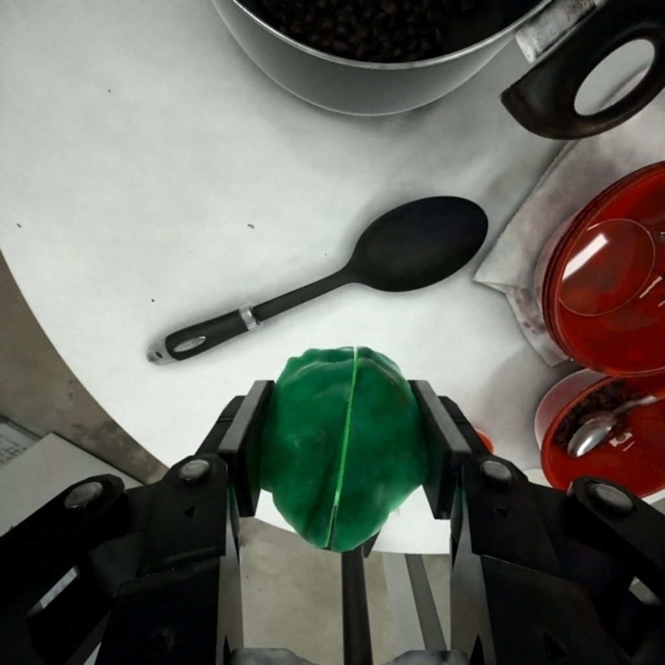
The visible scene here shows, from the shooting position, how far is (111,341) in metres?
0.312

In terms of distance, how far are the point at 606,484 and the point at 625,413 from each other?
0.389m

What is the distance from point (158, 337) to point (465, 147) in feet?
1.120

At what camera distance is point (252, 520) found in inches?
54.47

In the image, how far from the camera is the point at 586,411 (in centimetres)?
32.5

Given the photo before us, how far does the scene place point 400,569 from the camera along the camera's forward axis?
660mm

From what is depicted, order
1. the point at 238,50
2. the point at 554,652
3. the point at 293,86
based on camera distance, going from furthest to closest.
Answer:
the point at 238,50, the point at 293,86, the point at 554,652

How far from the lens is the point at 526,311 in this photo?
296 millimetres

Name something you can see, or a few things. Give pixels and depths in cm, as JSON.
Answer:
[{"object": "green toy vegetable", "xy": [310, 390], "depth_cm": 8.6}, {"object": "red handled spoon", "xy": [597, 424], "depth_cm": 32.8}, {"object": "black utensil", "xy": [443, 237], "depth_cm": 25.8}]

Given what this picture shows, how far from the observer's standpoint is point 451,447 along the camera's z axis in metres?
0.068

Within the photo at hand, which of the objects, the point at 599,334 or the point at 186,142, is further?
the point at 599,334

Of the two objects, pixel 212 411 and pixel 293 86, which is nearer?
pixel 293 86

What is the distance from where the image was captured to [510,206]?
26.8 cm

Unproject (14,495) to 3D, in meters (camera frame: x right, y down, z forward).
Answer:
(-1.077, 0.553, 1.007)

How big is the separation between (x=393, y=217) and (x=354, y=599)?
0.382m

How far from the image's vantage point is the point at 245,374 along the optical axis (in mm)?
325

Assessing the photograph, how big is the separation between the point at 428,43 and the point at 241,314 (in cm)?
25.8

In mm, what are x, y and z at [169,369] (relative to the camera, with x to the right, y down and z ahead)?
(-177, 40, 323)
